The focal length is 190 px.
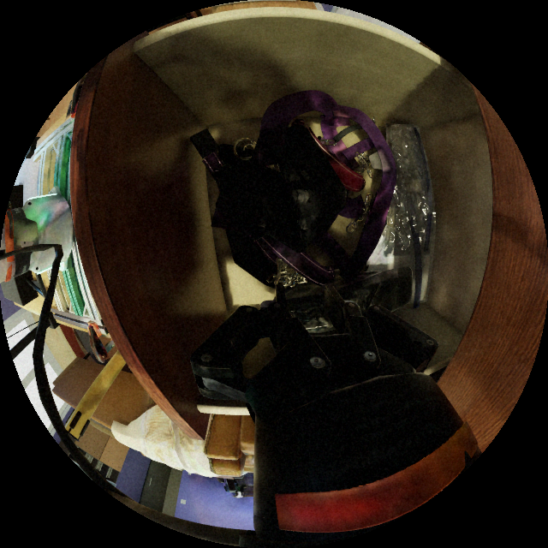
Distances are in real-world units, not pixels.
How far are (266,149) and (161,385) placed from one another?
208 mm

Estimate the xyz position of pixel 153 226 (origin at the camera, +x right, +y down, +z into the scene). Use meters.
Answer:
(-0.081, -0.032, 0.107)

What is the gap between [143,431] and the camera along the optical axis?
661 millimetres

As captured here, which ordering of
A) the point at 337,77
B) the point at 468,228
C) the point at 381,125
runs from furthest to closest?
the point at 381,125 → the point at 468,228 → the point at 337,77

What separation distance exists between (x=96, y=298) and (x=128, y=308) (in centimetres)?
1.9

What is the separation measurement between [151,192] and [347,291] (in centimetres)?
20.0

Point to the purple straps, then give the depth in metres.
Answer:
[309, 267], 0.206 metres

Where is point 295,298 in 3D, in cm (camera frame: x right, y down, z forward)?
(2.4, 2.7, 20.7)

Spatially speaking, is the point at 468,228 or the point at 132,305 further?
the point at 468,228

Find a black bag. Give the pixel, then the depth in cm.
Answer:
[303, 155], 15.1 cm

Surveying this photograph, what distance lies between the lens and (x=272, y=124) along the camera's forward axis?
13.1 cm

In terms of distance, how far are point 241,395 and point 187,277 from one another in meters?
0.119

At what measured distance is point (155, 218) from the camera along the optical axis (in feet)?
0.356

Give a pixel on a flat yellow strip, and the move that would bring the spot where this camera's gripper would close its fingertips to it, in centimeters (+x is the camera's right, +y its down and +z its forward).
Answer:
(105,380), offset (-65.6, 38.0, 25.4)

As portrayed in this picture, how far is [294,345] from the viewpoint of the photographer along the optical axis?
8.2cm

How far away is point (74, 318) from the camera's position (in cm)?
28.2

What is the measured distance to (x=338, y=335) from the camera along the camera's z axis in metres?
0.096

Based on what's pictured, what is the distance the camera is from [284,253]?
0.205 metres

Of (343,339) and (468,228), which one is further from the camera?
(468,228)

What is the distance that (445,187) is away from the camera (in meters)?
0.162
